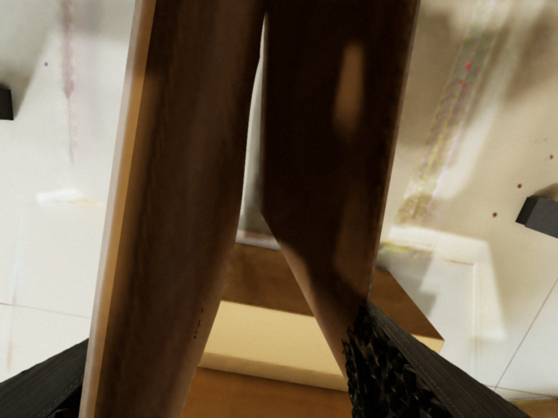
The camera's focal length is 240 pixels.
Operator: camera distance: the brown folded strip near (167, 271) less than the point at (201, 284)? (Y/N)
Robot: Y
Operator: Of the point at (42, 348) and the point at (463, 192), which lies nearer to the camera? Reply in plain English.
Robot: Comparing the point at (42, 348) and the point at (463, 192), the smaller distance from the camera belongs to the point at (463, 192).
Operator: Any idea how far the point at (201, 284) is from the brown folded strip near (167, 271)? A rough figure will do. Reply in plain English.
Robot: As the crow flies, the point at (201, 284) to the brown folded strip near (167, 271) is 5 cm.
